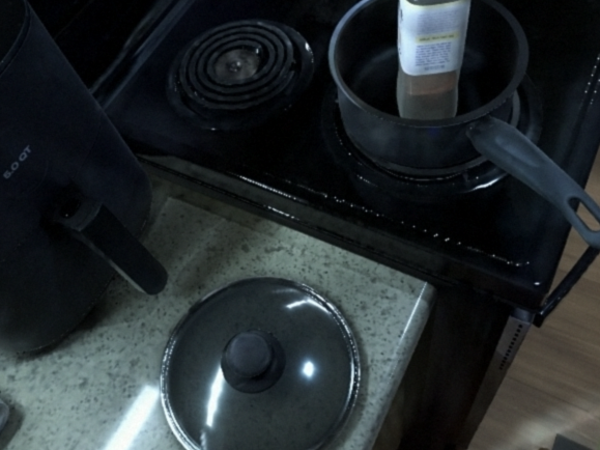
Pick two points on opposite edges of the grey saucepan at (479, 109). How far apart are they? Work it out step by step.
Physical size ≈ 15.1 cm
Edge pixels: (457, 162), (517, 20)
Apparent size = √((517 - 457)² + (162 - 20)²) = 154 px
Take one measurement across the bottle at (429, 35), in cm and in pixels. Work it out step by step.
Physical size ≈ 6.1 cm
Edge pixels: (398, 35), (466, 36)
Apparent size = √((466 - 398)² + (36 - 35)²) = 68 px
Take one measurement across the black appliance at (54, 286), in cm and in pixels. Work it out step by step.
Physical size ≈ 23.7 cm
Edge pixels: (1, 351), (147, 174)
Apparent size = √((147 - 1)² + (351 - 174)²) = 229 px
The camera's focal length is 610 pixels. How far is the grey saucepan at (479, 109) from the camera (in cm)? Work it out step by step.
Depth = focal length · physical size / apparent size = 610 · 15.1 / 154 = 59.8 cm
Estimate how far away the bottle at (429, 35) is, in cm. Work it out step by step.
Depth = focal length · physical size / apparent size = 610 · 6.1 / 68 = 54.7 cm
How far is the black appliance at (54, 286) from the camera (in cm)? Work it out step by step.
Depth = focal length · physical size / apparent size = 610 · 23.7 / 229 = 63.1 cm
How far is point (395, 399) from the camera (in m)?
0.912
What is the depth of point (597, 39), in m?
0.690
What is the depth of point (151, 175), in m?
0.758
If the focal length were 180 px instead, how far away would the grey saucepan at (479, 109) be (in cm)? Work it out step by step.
Depth = focal length · physical size / apparent size = 180 · 15.1 / 154 = 17.6 cm
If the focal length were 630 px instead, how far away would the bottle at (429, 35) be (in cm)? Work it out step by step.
Depth = focal length · physical size / apparent size = 630 · 6.1 / 68 = 56.5 cm
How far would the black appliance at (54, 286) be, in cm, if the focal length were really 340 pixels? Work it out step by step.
Depth = focal length · physical size / apparent size = 340 · 23.7 / 229 = 35.2 cm
